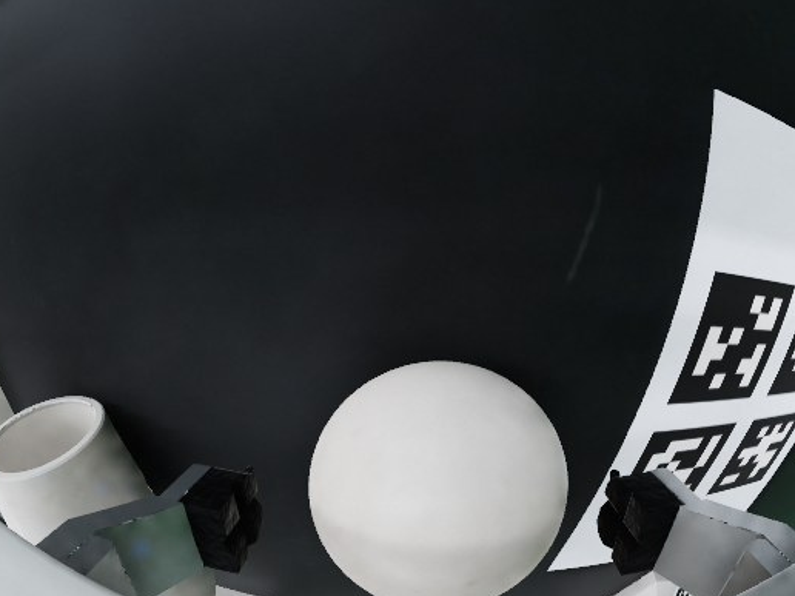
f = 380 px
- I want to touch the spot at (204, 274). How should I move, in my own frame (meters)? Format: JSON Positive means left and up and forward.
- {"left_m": 0.063, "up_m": 0.050, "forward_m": 0.025}
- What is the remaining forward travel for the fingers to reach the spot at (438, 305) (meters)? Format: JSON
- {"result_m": 0.026}
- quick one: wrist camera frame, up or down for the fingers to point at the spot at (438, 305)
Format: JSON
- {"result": "up"}
